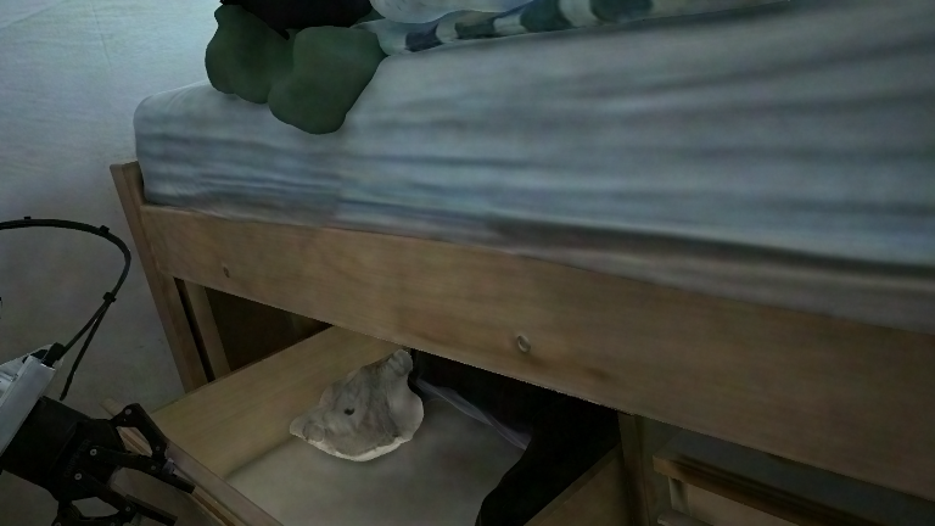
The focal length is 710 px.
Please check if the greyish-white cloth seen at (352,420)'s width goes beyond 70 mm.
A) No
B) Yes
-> B
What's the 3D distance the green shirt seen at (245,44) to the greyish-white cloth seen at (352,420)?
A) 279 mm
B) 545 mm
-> B
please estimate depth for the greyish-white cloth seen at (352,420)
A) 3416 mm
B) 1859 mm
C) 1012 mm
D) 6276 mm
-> C
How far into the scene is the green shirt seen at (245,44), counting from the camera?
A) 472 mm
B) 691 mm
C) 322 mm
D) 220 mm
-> B
